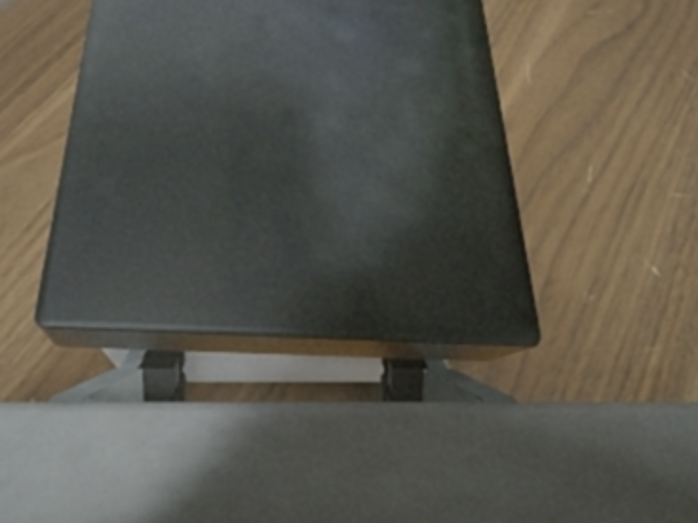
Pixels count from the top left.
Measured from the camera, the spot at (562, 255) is 23.8 cm away.
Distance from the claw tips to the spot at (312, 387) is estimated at 3.9 cm.
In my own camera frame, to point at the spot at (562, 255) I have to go up.
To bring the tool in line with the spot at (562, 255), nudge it right.
